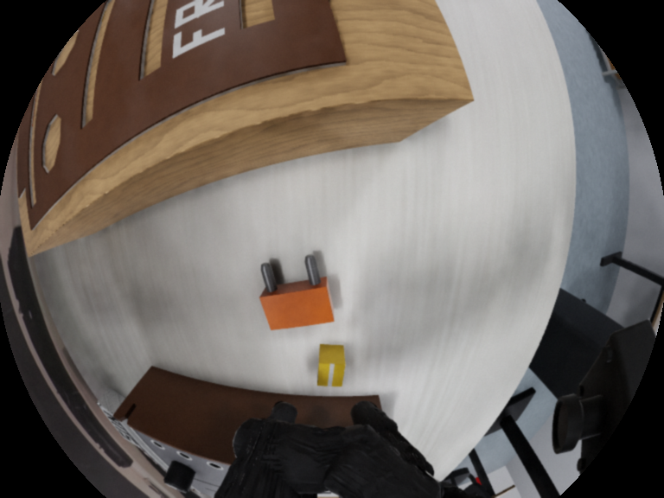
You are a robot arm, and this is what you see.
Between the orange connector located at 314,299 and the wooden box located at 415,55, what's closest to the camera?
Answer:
The wooden box
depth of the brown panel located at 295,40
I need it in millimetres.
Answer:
43 millimetres
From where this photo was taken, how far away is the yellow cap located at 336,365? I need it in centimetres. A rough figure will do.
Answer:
14 centimetres
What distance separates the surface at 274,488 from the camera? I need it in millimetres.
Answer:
31 millimetres
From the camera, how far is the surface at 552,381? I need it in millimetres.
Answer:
199 millimetres
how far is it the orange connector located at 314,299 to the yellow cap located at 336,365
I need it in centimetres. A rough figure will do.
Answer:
5 centimetres
